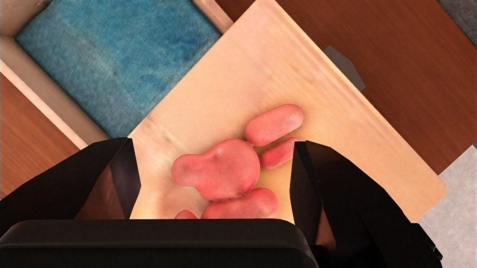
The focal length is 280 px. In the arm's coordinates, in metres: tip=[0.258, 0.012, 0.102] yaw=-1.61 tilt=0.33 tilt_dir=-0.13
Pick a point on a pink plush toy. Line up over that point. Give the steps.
Pink plush toy: at (224, 167)
Where the gripper would land: (219, 154)
Error right in the image ≈ 0.002 m
Error up in the image ≈ -0.005 m
Image right, in the arm's axes = (cos(yaw), sin(yaw)) = (cos(-1.61), sin(-1.61)) = (-0.039, -0.999)
Image up, in the arm's axes = (-sin(yaw), cos(yaw)) = (0.999, -0.039)
Move = error right × image right + error up × image up = 0.002 × (-0.039, -0.999) + (-0.005) × (0.999, -0.039) = (-0.005, -0.002) m
New position = tip + move = (0.258, 0.012) + (-0.005, -0.002) = (0.253, 0.010) m
Length of the move = √((-0.005)² + (-0.002)²) = 0.005 m
Lined up before moving (within 0.02 m)? 0.005 < 0.02, so yes
